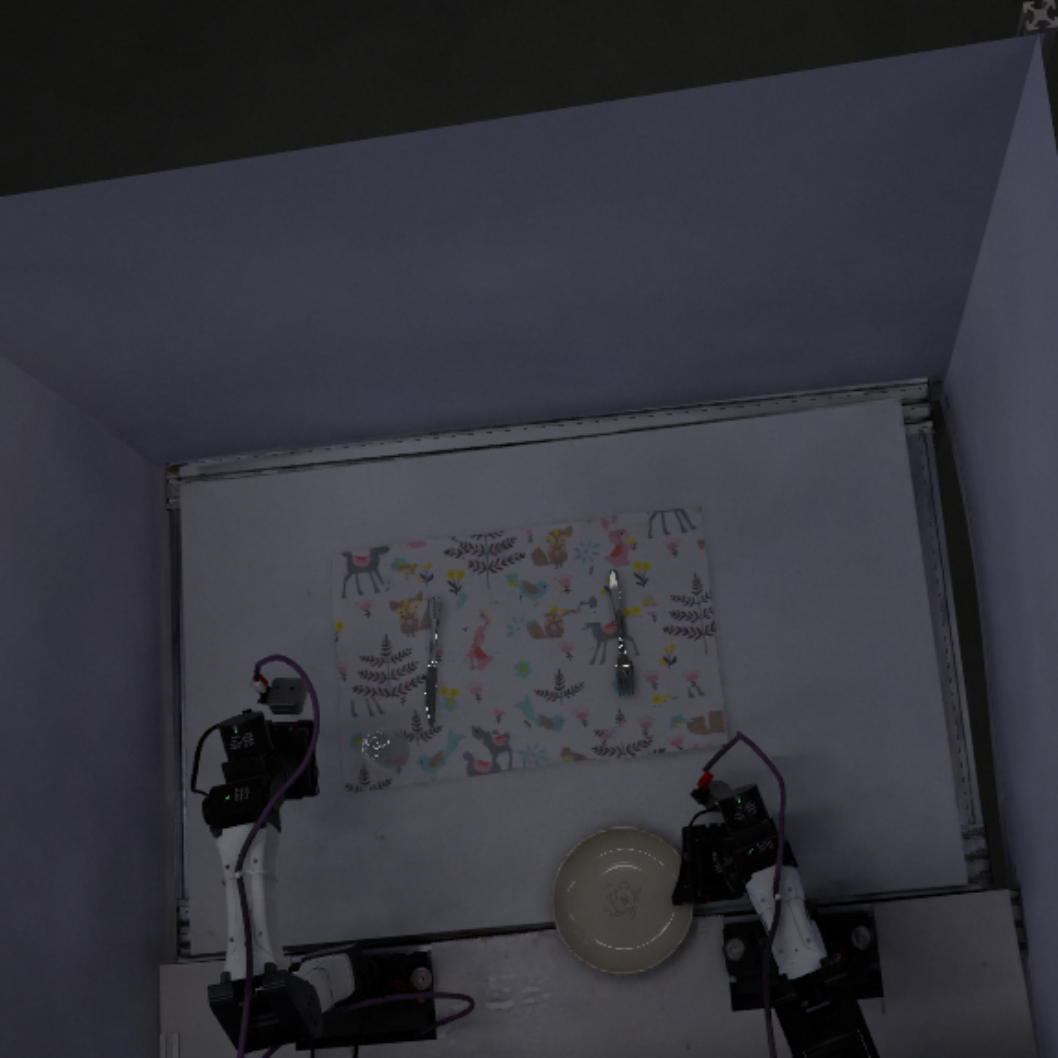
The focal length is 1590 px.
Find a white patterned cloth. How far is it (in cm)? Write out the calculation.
Location: (493, 689)
Endpoints: (340, 672), (714, 624)
Size in pixels = √((714 − 340)² + (672 − 624)²) = 377 px
Physical size ≈ 55.2 cm
Distance = focal length × physical size ÷ size in pixels = 1590 × 55.2 ÷ 377 = 232.8 cm
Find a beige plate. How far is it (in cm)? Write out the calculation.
Location: (601, 880)
Endpoints: (601, 830), (639, 971)
Size in pixels = √((639 − 601)² + (971 − 830)²) = 146 px
Physical size ≈ 19.7 cm
Distance = focal length × physical size ÷ size in pixels = 1590 × 19.7 ÷ 146 = 214.5 cm
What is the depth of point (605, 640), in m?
2.306
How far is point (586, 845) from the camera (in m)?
2.225
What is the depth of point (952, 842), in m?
2.194
